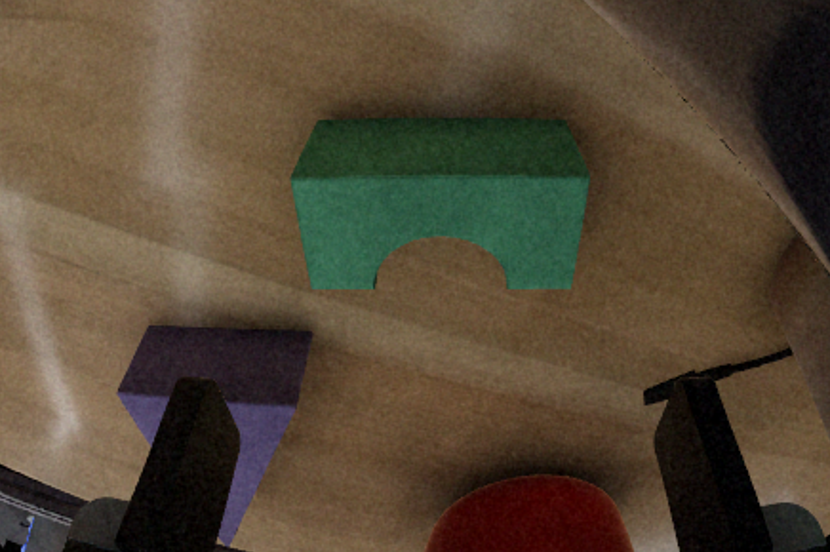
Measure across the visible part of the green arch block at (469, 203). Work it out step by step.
True size ≈ 7.3 cm
Endpoints: (295, 203), (586, 203)
Apparent size = 586 - 295 = 291 px
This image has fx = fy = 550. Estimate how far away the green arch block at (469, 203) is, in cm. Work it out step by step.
Distance = focal length · true size / apparent size = 550 · 7.3 / 291 = 13.8 cm
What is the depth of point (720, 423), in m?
0.08
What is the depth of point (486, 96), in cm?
15.3
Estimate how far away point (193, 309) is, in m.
0.20
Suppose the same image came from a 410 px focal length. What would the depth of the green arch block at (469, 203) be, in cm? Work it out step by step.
Distance = focal length · true size / apparent size = 410 · 7.3 / 291 = 10.3 cm
